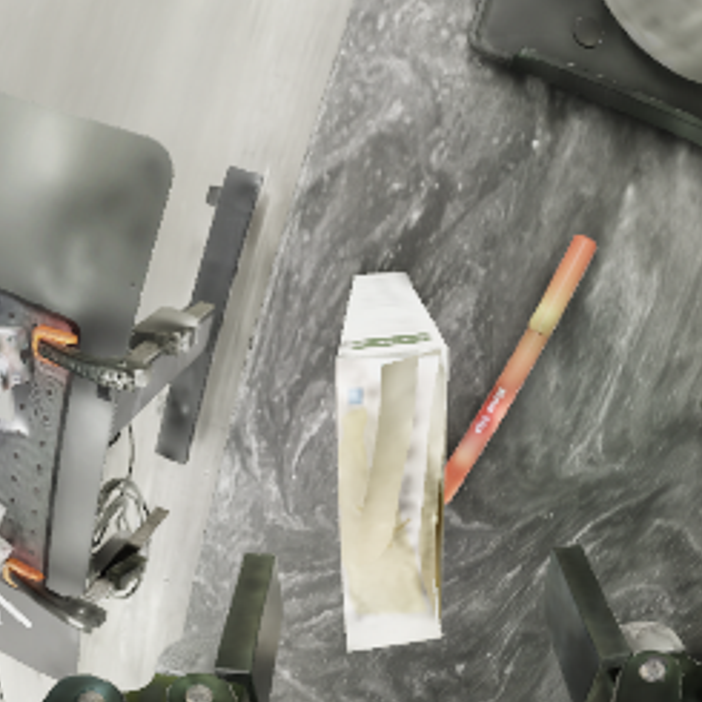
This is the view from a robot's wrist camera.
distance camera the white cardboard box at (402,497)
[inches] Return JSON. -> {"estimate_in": 5.7}
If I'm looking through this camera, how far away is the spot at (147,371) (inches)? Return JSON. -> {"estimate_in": 16.3}
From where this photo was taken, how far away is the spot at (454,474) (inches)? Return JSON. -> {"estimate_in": 12.2}
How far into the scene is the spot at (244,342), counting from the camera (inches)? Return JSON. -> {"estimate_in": 47.4}
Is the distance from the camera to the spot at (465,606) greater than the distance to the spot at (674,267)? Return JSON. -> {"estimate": true}
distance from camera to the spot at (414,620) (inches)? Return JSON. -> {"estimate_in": 6.2}
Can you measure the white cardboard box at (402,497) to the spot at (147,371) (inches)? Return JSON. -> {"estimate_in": 12.4}
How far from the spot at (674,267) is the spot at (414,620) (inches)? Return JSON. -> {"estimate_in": 9.7}
